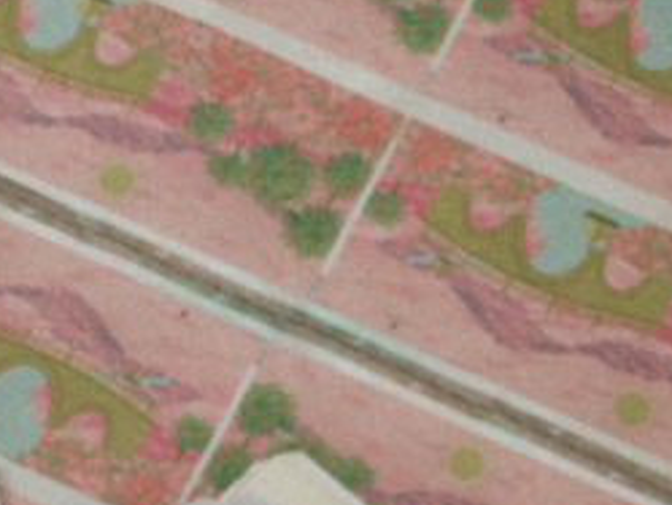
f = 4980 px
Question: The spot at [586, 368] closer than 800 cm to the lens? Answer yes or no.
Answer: Yes

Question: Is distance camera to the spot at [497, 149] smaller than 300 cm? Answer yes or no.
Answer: No

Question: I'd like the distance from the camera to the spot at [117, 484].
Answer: 452 cm

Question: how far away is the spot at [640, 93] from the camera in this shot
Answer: 469 cm

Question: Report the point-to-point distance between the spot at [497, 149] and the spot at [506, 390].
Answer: 24 cm

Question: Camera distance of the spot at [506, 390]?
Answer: 456 cm

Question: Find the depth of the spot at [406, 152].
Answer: 466 cm

